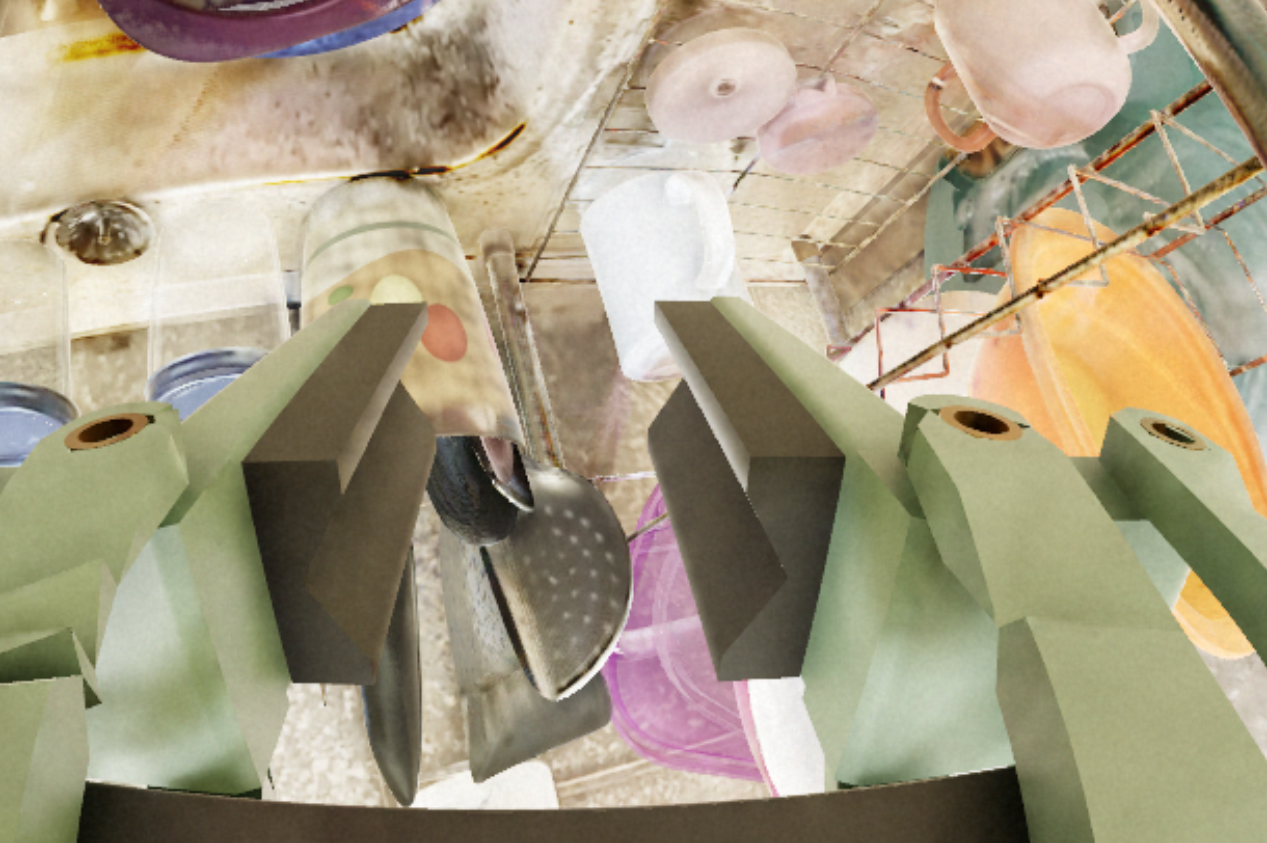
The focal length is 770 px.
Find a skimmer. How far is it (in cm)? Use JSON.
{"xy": [555, 586], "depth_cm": 37.2}
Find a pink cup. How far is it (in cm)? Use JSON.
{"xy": [1000, 17], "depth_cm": 23.9}
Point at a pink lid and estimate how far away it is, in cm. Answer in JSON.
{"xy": [804, 146], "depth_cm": 36.5}
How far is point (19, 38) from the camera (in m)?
0.294
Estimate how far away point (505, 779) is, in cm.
41.4
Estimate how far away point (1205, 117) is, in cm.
24.4
